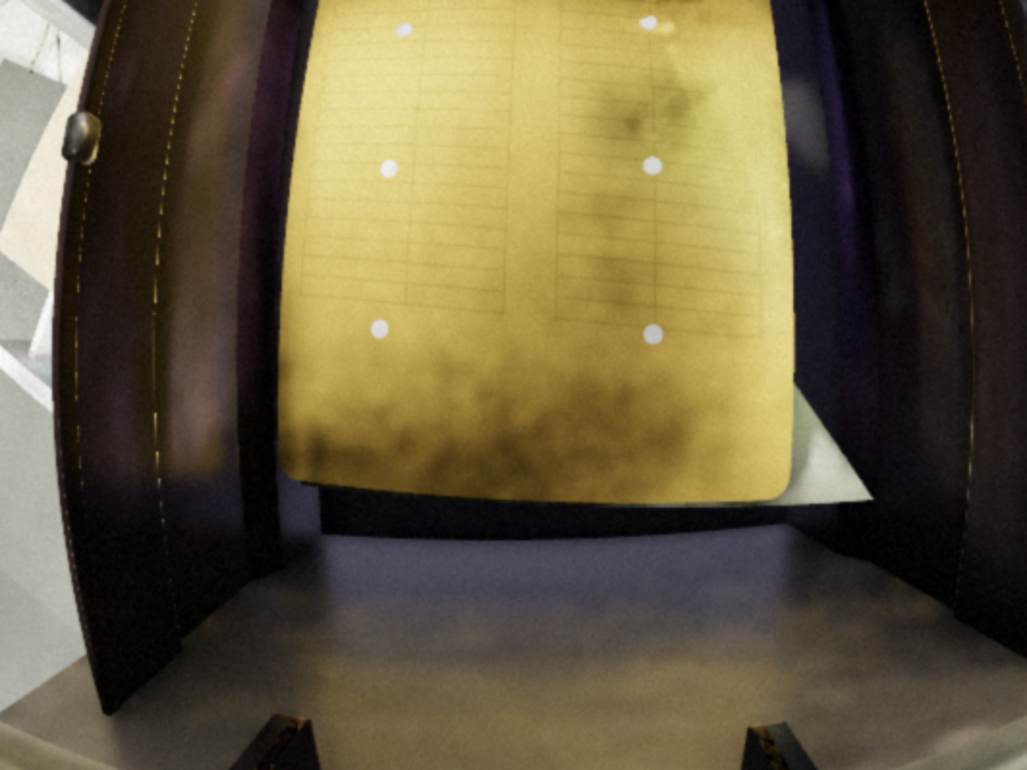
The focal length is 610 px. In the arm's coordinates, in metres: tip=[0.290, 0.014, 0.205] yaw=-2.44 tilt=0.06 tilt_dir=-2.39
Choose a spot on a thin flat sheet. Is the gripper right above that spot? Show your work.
Thin flat sheet: at (811, 471)
Going straight down, the gripper lands at: (522, 486)
Gap right in the picture ≈ 0.131 m
Gap up in the picture ≈ 0.025 m
Picture right, in the arm's axes = (cos(yaw), sin(yaw)) = (cos(-2.44), sin(-2.44)) = (-0.764, -0.645)
Picture up, in the arm's axes = (-sin(yaw), cos(yaw)) = (0.645, -0.764)
Move = gap right × picture right + gap up × picture up = 0.131 × (-0.764, -0.645) + 0.025 × (0.645, -0.764) = (-0.084, -0.104) m
New position = tip + move = (0.290, 0.014) + (-0.084, -0.104) = (0.206, -0.090) m
Distance to move = √((-0.084)² + (-0.104)²) = 0.134 m
Lined up (within 0.02 m)? 0.134 ≥ 0.02, so no
